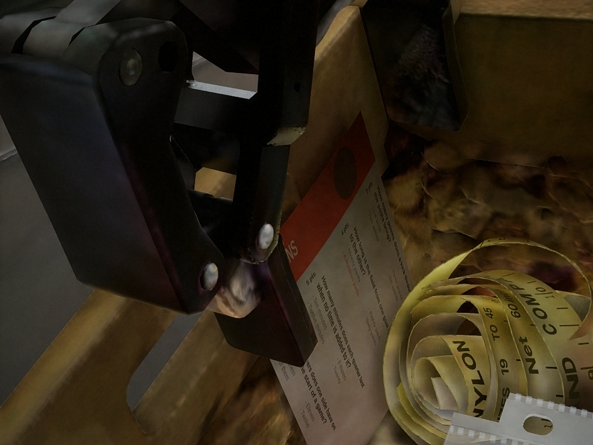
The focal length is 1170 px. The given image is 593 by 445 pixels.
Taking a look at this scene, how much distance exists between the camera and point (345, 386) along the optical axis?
0.327 metres

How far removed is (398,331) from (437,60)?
83 millimetres

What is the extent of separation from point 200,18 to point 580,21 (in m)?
0.116

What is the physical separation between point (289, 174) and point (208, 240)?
0.298 feet

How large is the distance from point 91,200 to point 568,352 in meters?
0.152

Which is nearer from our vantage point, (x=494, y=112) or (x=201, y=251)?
(x=201, y=251)

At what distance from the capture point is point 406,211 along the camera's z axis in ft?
1.164

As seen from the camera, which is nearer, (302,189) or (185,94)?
(185,94)

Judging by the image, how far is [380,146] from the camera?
1.116 ft

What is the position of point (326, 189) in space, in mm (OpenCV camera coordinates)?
(8, -9, 302)

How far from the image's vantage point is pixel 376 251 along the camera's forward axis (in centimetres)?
33.2

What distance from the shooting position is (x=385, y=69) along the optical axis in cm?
30.5

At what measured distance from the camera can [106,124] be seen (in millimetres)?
185

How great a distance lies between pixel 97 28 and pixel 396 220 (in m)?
0.179

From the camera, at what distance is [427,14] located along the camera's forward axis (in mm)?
285

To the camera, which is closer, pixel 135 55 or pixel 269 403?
pixel 135 55

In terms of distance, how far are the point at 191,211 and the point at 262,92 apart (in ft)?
0.092

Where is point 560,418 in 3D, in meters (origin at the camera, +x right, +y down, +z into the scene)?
(0.063, 0.047, 0.280)

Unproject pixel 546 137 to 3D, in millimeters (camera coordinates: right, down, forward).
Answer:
(68, -23, 316)

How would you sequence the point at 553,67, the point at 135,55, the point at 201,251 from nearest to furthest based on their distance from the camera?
1. the point at 135,55
2. the point at 201,251
3. the point at 553,67

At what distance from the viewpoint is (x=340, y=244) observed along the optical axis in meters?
0.312

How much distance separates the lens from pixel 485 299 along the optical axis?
32.8 cm

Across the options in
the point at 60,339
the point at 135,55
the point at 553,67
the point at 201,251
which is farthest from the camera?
the point at 553,67
